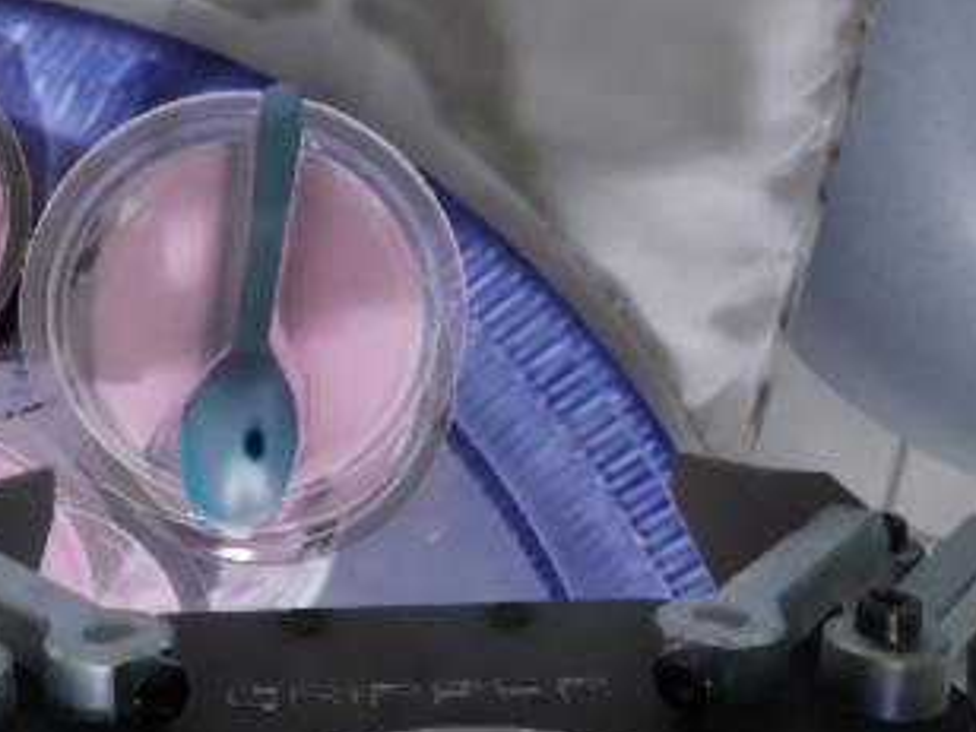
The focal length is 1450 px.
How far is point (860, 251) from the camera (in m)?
0.60
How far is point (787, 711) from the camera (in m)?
0.12
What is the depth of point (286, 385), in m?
0.26
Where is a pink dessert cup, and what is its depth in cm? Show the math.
Location: (274, 362)
Edge pixels: (44, 410), (443, 210)
Size in the image = √((443 - 44)² + (410 - 210)²) = 446 px
True size ≈ 8.0 cm
Distance from the camera = focal length × true size / size in the image = 1450 × 8.0 / 446 = 26.0 cm
